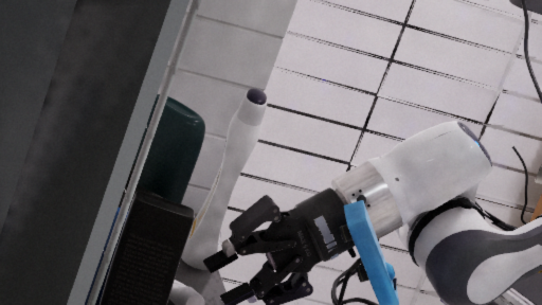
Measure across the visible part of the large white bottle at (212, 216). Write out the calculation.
Physical size ≈ 19.2 cm
Edge pixels: (195, 267), (246, 123)
Apparent size = √((246 − 195)² + (267 − 123)²) = 153 px
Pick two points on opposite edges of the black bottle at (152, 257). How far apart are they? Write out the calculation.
Physical size ≈ 7.0 cm
Edge pixels: (116, 246), (178, 266)
Apparent size = √((178 − 116)² + (266 − 246)²) = 65 px
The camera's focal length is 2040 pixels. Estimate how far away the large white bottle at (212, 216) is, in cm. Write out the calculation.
Distance from the camera = focal length × physical size ÷ apparent size = 2040 × 19.2 ÷ 153 = 256.0 cm
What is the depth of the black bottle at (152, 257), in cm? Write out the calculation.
Distance from the camera = focal length × physical size ÷ apparent size = 2040 × 7.0 ÷ 65 = 219.7 cm
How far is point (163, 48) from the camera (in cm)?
204.9
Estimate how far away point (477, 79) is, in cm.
388.9
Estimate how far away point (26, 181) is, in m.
2.55
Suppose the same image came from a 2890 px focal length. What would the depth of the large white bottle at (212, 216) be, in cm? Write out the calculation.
Distance from the camera = focal length × physical size ÷ apparent size = 2890 × 19.2 ÷ 153 = 362.7 cm
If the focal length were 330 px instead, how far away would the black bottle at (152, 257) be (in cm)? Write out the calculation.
Distance from the camera = focal length × physical size ÷ apparent size = 330 × 7.0 ÷ 65 = 35.5 cm
